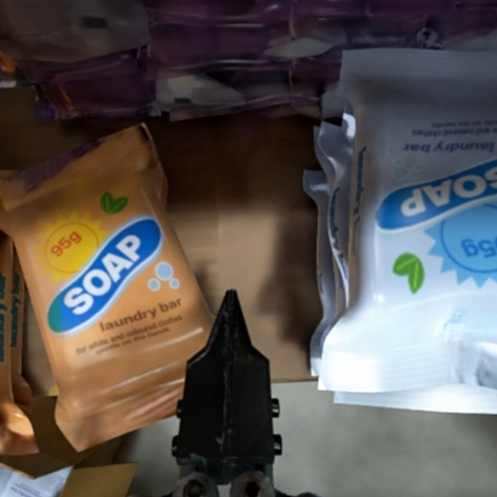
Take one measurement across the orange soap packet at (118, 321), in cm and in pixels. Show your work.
Physical size ~ 14.2 cm
Endpoints: (62, 153), (152, 423)
Apparent size = sqrt((152 - 62)**2 + (423 - 153)**2) = 285 px
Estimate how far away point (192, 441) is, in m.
0.09
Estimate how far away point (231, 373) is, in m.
0.11
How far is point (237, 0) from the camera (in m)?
0.19
